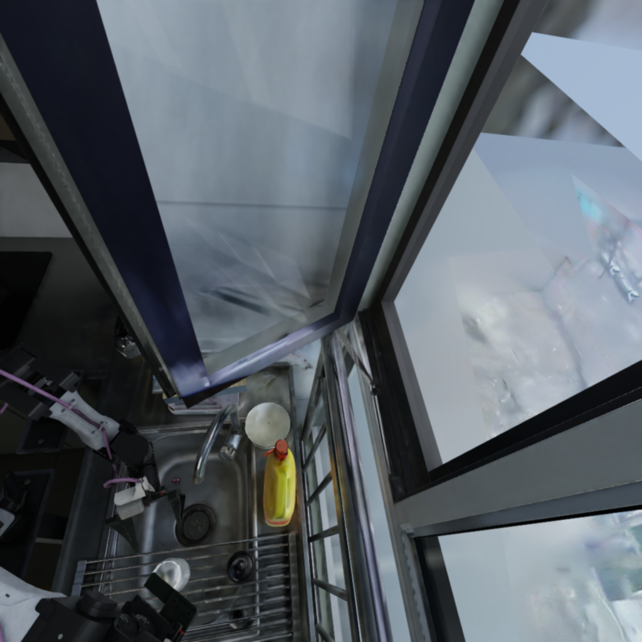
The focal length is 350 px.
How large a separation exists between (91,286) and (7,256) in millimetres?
317

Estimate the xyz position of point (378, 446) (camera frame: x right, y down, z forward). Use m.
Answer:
(0.112, 0.244, 0.669)

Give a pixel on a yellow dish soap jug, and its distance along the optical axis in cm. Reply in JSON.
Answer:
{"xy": [279, 472], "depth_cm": 73.0}

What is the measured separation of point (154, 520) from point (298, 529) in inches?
17.11

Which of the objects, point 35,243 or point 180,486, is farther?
point 35,243

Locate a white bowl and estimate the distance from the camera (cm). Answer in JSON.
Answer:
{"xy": [270, 429], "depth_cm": 97.9}

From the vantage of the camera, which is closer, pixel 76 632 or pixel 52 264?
pixel 76 632

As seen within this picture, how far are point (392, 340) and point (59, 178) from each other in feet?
1.872

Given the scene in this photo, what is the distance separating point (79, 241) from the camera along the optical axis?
1.080 ft

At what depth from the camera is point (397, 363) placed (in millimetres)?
669

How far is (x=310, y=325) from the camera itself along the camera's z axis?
0.710 meters

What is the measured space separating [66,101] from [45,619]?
49.8 centimetres

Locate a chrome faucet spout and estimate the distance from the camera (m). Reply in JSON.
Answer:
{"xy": [197, 479], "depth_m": 0.691}

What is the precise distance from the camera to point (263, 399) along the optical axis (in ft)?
3.396

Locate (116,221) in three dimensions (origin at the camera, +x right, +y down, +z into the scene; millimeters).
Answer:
(-171, -83, 288)

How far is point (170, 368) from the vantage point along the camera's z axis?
49.6 cm

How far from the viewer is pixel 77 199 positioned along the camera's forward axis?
0.926 feet

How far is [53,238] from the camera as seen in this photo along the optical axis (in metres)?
1.275

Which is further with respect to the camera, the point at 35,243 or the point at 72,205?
the point at 35,243

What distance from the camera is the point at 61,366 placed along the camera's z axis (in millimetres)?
615
